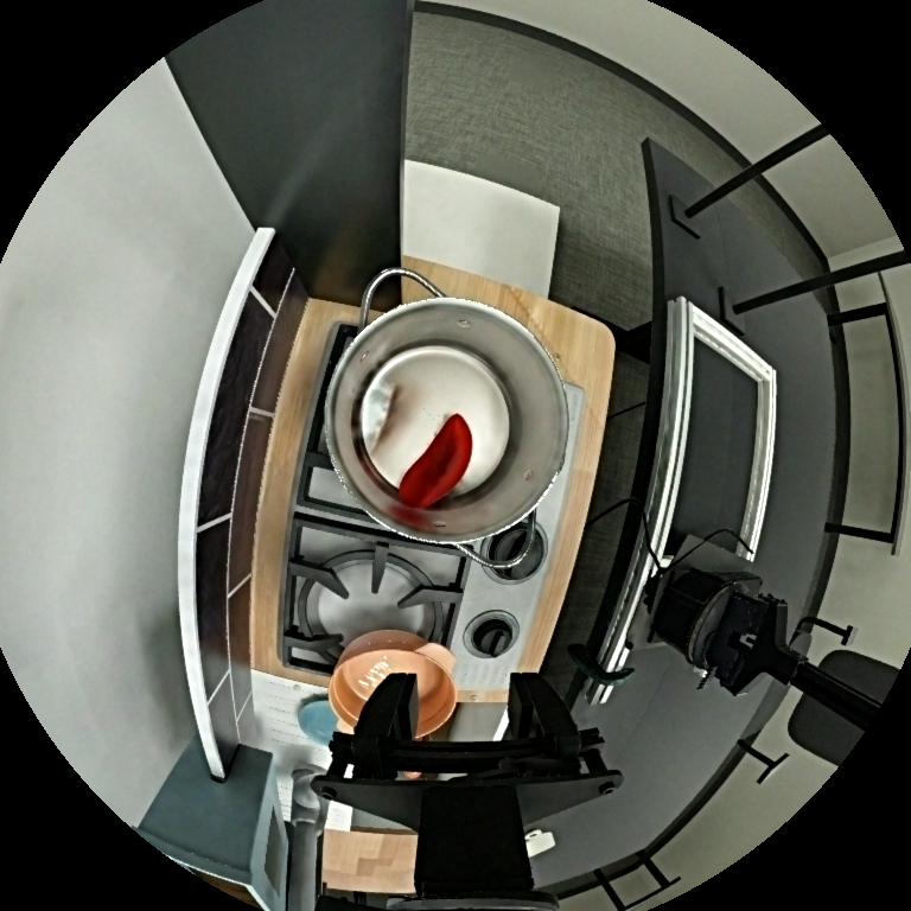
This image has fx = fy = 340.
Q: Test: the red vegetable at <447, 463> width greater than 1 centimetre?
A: yes
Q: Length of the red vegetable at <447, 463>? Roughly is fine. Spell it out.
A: six centimetres
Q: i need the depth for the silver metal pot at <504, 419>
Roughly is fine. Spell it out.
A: twenty-four centimetres
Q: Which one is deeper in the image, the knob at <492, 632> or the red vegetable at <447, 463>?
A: the knob
